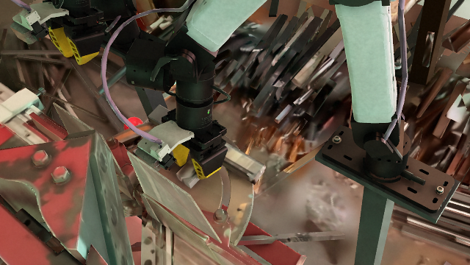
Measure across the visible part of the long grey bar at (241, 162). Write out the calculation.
Actual size ≈ 3.7 cm
Opposite edges: (235, 173), (247, 154)
Apparent size = √((247 - 235)² + (173 - 154)²) = 22 px
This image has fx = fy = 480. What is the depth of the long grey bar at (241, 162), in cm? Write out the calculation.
Distance = focal length · actual size / apparent size = 480 · 3.7 / 22 = 80.7 cm
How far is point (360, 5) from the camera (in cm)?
48.9
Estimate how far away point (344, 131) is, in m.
0.811
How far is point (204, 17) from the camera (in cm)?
58.1
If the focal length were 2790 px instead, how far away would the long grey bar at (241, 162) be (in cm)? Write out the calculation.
Distance = focal length · actual size / apparent size = 2790 · 3.7 / 22 = 469.2 cm
